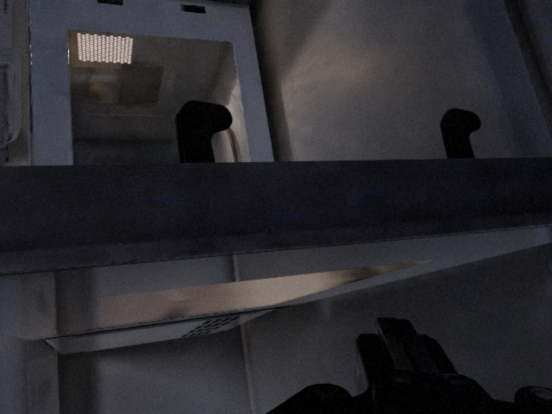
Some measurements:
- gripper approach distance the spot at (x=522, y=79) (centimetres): 14.1
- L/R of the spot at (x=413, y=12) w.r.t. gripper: right
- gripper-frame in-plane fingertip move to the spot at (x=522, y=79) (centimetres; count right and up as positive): [9.8, 9.4]
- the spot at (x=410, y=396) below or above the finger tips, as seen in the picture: below
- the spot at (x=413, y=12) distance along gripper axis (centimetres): 19.9
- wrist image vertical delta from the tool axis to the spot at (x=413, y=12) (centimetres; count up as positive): 14.2
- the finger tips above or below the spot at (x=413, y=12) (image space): below
